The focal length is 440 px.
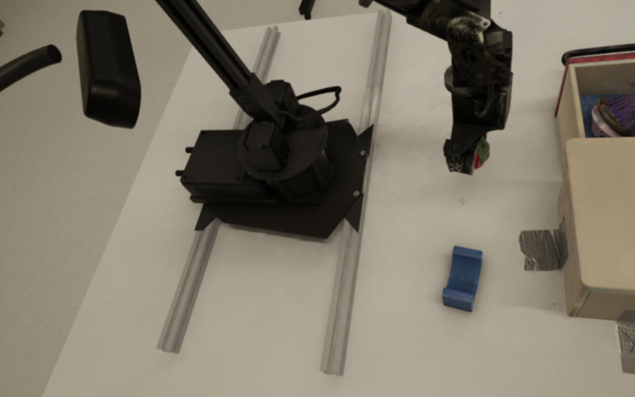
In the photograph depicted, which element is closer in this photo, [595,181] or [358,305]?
[595,181]

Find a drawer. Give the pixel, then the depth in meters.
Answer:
(586,72), 0.482 meters

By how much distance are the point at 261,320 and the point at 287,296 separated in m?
0.041

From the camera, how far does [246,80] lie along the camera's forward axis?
0.442 metres

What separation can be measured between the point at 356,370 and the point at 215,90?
0.546 metres

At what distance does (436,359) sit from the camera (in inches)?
17.64

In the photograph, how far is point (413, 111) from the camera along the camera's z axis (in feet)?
2.066

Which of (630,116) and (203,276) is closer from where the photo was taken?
(630,116)

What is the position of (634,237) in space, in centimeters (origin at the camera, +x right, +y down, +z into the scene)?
(25.5, 3.1, 35.4)

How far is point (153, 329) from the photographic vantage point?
0.566 meters

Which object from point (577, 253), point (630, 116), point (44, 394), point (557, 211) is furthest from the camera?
point (44, 394)

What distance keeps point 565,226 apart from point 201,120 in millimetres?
572

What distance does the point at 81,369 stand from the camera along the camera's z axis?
566 mm

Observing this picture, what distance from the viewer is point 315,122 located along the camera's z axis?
1.713 ft

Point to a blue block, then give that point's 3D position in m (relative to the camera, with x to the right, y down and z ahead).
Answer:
(464, 301), at (0.147, 0.103, 0.441)

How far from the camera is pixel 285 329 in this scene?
1.683 ft

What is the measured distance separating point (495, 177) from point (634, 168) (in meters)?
0.163

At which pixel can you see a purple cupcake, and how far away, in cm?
[618, 113], 44.3 cm

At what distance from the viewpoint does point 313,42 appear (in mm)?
779

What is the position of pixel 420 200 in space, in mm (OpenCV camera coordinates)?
(128, 2, 550)
